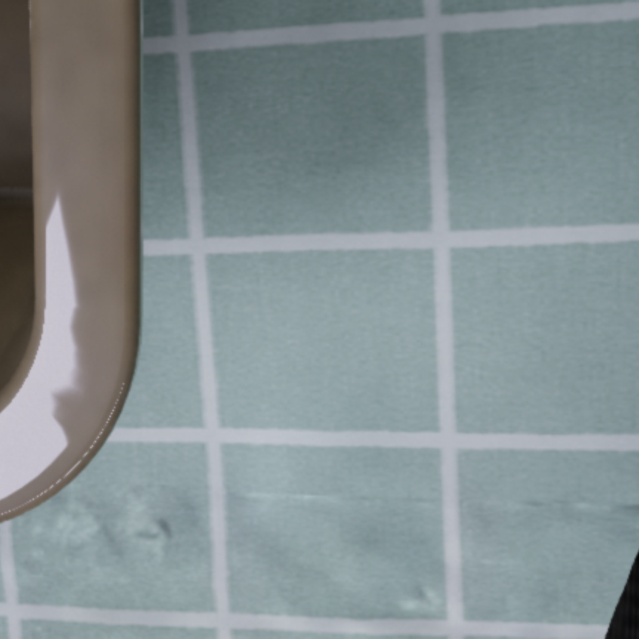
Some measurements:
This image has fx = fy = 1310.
Lining my fingers up with the spot at (545, 376) takes a sideways move of 71 millimeters to the right.
To be level with the spot at (550, 299), the gripper must still advance 128 millimeters.
To grasp the spot at (550, 299), the jaws have to slide right.
From where the picture was taken, the spot at (545, 376) is about 252 millimeters away.
